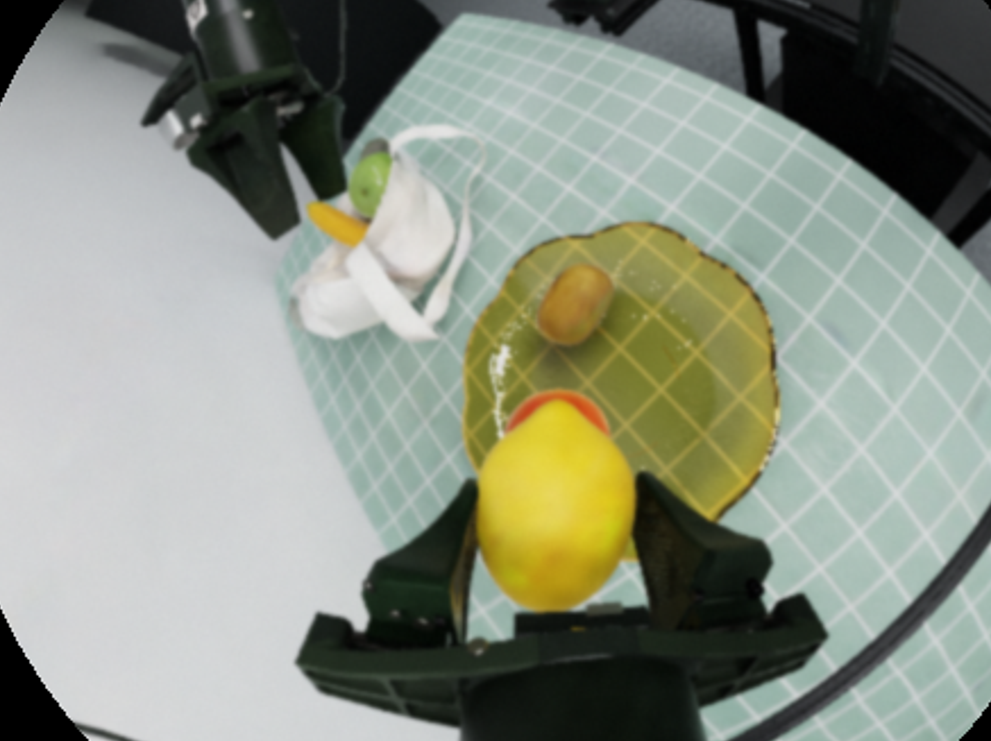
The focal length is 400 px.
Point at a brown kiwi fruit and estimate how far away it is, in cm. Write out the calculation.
Location: (563, 316)
Endpoints: (550, 339), (599, 267)
Apparent span = √((599 − 550)² + (339 − 267)²) = 87 px
Actual span ≈ 6.4 cm
Distance from the camera = focal length × actual span / apparent span = 400 × 6.4 / 87 = 29.4 cm
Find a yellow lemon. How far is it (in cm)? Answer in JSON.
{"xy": [572, 470], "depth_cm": 12.7}
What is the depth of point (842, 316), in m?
0.223
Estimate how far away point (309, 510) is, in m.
0.390
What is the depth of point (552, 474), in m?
0.126
